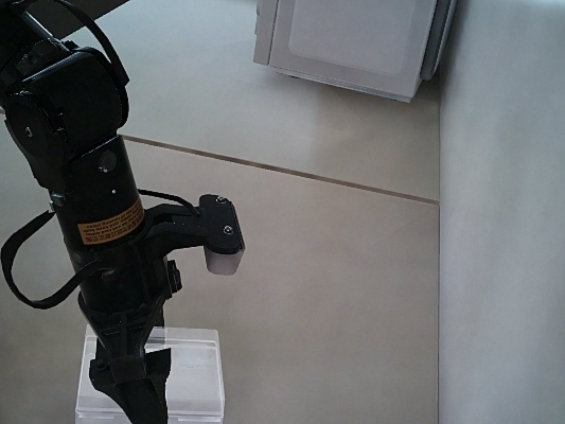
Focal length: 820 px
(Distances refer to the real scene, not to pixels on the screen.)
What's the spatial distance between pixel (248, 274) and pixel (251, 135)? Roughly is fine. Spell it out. Thirty-nine centimetres
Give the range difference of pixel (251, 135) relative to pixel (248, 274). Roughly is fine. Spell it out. Thirty-four centimetres
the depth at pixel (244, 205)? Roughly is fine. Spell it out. One hundred two centimetres
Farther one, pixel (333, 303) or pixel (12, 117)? Pixel (333, 303)
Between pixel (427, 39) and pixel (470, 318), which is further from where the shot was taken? Pixel (427, 39)
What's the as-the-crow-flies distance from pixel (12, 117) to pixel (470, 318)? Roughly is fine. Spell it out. Thirty-eight centimetres
